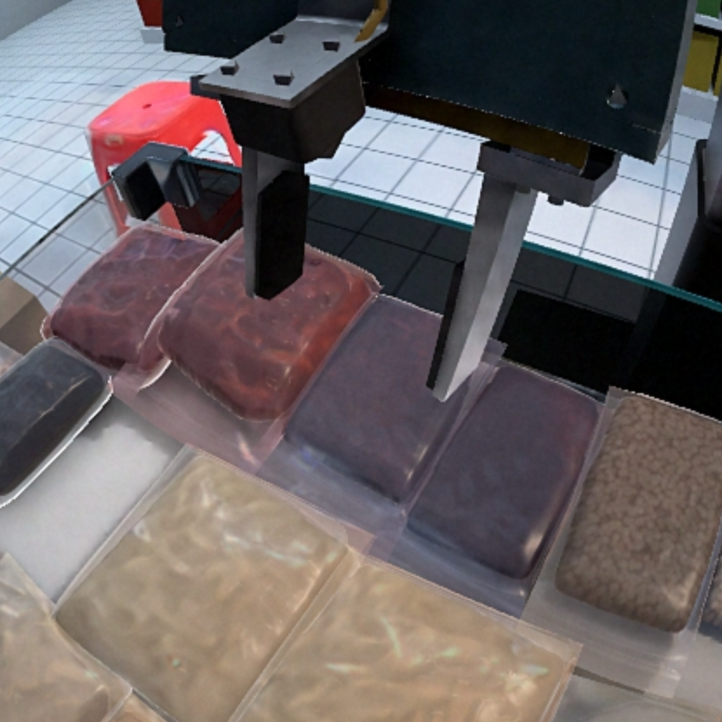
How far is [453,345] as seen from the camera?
0.150 metres

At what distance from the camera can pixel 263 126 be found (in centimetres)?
10.5

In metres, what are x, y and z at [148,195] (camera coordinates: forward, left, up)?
(0.376, 0.158, 0.122)

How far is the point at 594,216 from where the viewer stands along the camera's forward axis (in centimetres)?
152.7

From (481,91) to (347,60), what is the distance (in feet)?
0.094

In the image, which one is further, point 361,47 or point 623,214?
point 623,214

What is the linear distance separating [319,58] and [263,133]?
0.78 inches

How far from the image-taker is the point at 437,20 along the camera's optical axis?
10.0cm

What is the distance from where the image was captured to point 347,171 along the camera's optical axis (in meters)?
1.778

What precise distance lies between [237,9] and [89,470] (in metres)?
0.279

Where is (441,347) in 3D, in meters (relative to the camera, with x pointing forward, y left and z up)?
(0.153, -0.022, 0.004)

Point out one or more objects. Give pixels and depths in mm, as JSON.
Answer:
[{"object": "beige vacuum-sealed bag", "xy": [427, 677], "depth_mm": 190}, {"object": "dark purple bag", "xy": [501, 447], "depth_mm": 269}]

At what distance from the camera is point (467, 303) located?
0.141 meters

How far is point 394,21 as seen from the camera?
105 millimetres

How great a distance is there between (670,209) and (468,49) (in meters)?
1.758

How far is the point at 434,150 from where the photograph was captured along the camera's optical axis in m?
1.803

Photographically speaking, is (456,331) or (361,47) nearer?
(361,47)

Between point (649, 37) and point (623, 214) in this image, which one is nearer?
point (649, 37)
